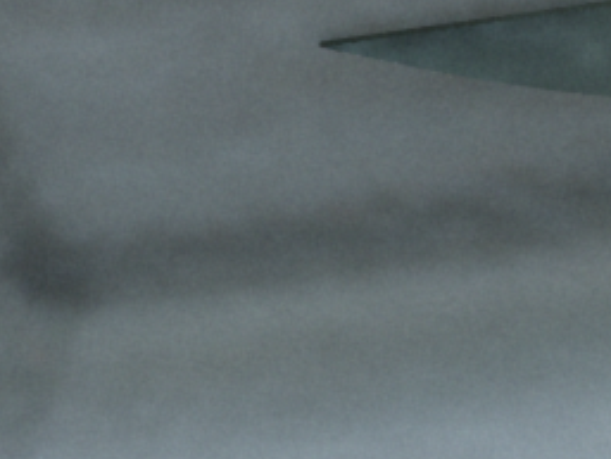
Q: Estimate the camera's range to the point at (265, 445). Measure in mm.
A: 183 millimeters.
Q: Tell me the distance from the camera to the point at (350, 277). Measure in mm.
A: 196 millimeters.
Q: For this image, determine the depth of the point at (383, 441). Measure in mm.
A: 179 millimeters.
Q: What distance separates the point at (265, 445) from the point at (350, 277)? Measure in mm.
A: 24 millimeters.
